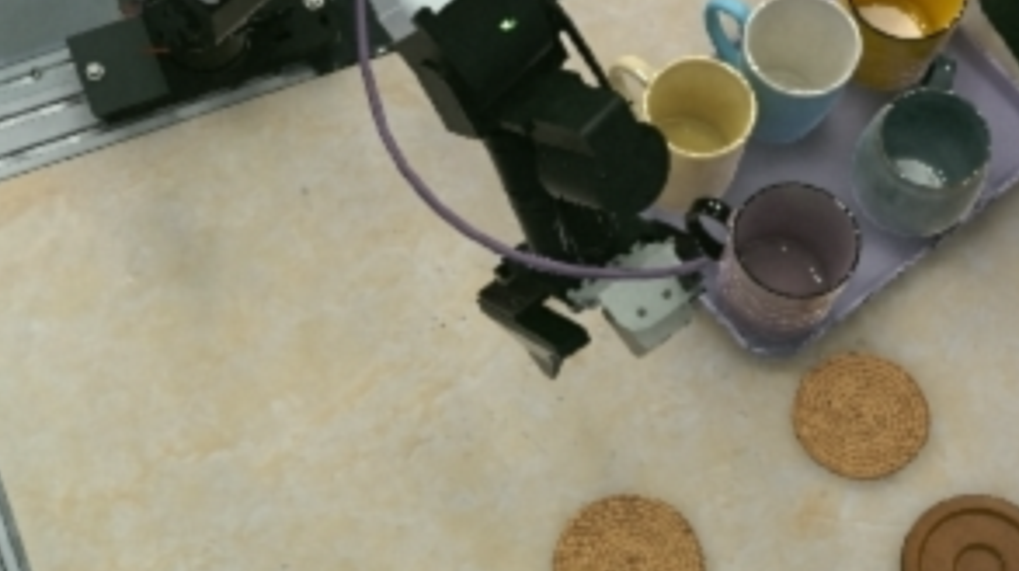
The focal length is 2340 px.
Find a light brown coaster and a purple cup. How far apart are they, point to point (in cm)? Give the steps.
Light brown coaster: pixel (867, 423), depth: about 170.0 cm
Purple cup: pixel (780, 224), depth: about 171.8 cm
Difference in the image plane: about 15.8 cm
Depth difference = 171.8 - 170.0 = 1.8 cm
Straight-line distance = sqrt(difference in the image plane^2 + depth difference^2) = sqrt(15.8^2 + 1.8^2) = 15.9 cm
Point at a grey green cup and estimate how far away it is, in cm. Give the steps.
Pixel: (892, 172)
Edge pixels: (870, 218), (975, 108)
Apparent size = sqrt((975 - 870)^2 + (218 - 108)^2) = 152 px
Actual size: about 10.6 cm
Depth = focal length * actual size / apparent size = 2340 * 10.6 / 152 = 163.2 cm
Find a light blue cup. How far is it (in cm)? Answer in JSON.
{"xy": [805, 71], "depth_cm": 176.7}
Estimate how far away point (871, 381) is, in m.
1.709
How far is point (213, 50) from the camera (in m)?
1.740
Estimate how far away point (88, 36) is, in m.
1.782
